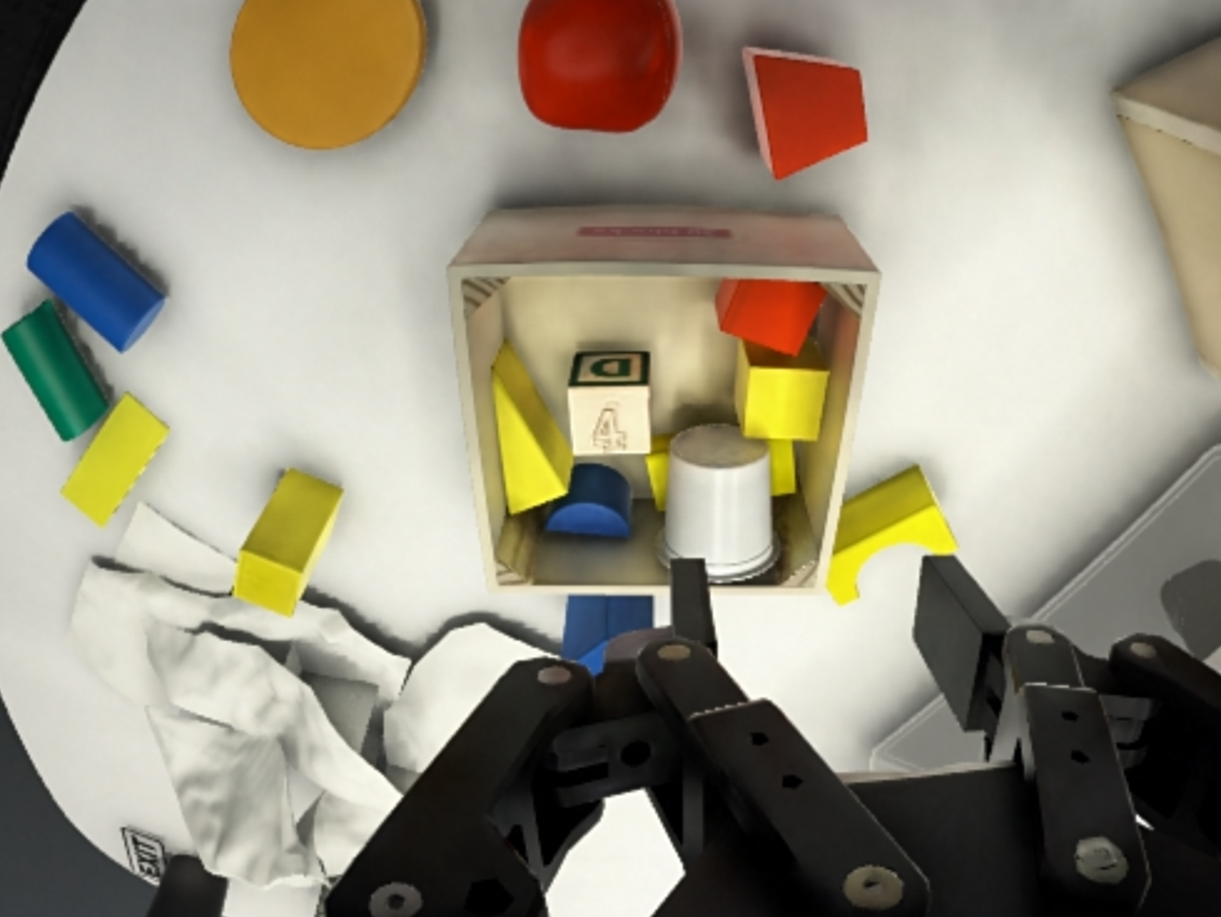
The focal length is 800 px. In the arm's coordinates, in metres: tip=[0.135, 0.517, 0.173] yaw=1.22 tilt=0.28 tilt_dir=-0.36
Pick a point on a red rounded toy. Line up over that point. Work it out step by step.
Red rounded toy: pixel (591, 80)
Spot straight below the gripper: (752, 341)
Error right in the image: about -0.053 m
Error up in the image: about 0.092 m
Image right, in the arm's axes = (cos(yaw), sin(yaw)) = (cos(1.22), sin(1.22)) = (0.344, 0.939)
Image up, in the arm's axes = (-sin(yaw), cos(yaw)) = (-0.939, 0.344)
Move = error right * image right + error up * image up = -0.053 * (0.344, 0.939) + 0.092 * (-0.939, 0.344) = (-0.105, -0.018) m
Goal = tip + move = (0.135, 0.517) + (-0.105, -0.018) = (0.030, 0.499) m
Distance to move = sqrt((-0.105)^2 + (-0.018)^2) = 0.107 m
Already lined up (within 0.02 m)? 0.107 >= 0.02, so no
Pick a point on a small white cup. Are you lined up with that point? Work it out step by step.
Small white cup: pixel (706, 524)
Spot straight below the gripper: (752, 341)
Error right in the image: about -0.016 m
Error up in the image: about -0.061 m
Image right, in the arm's axes = (cos(yaw), sin(yaw)) = (cos(1.22), sin(1.22)) = (0.344, 0.939)
Image up, in the arm's axes = (-sin(yaw), cos(yaw)) = (-0.939, 0.344)
Move = error right * image right + error up * image up = -0.016 * (0.344, 0.939) + (-0.061) * (-0.939, 0.344) = (0.052, -0.036) m
Goal = tip + move = (0.135, 0.517) + (0.052, -0.036) = (0.187, 0.481) m
Distance to move = sqrt(0.052^2 + (-0.036)^2) = 0.063 m
Lined up (within 0.02 m)? 0.063 >= 0.02, so no
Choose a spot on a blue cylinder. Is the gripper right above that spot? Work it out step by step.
Blue cylinder: pixel (78, 275)
Spot straight below the gripper: (752, 341)
Error right in the image: about -0.266 m
Error up in the image: about 0.045 m
Image right, in the arm's axes = (cos(yaw), sin(yaw)) = (cos(1.22), sin(1.22)) = (0.344, 0.939)
Image up, in the arm's axes = (-sin(yaw), cos(yaw)) = (-0.939, 0.344)
Move = error right * image right + error up * image up = -0.266 * (0.344, 0.939) + 0.045 * (-0.939, 0.344) = (-0.134, -0.234) m
Goal = tip + move = (0.135, 0.517) + (-0.134, -0.234) = (0.001, 0.283) m
Distance to move = sqrt((-0.134)^2 + (-0.234)^2) = 0.270 m
Lined up (within 0.02 m)? 0.270 >= 0.02, so no
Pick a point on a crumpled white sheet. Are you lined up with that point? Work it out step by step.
Crumpled white sheet: pixel (245, 816)
Spot straight below the gripper: (752, 341)
Error right in the image: about -0.267 m
Error up in the image: about -0.242 m
Image right, in the arm's axes = (cos(yaw), sin(yaw)) = (cos(1.22), sin(1.22)) = (0.344, 0.939)
Image up, in the arm's axes = (-sin(yaw), cos(yaw)) = (-0.939, 0.344)
Move = error right * image right + error up * image up = -0.267 * (0.344, 0.939) + (-0.242) * (-0.939, 0.344) = (0.135, -0.334) m
Goal = tip + move = (0.135, 0.517) + (0.135, -0.334) = (0.270, 0.183) m
Distance to move = sqrt(0.135^2 + (-0.334)^2) = 0.360 m
Lined up (within 0.02 m)? 0.360 >= 0.02, so no
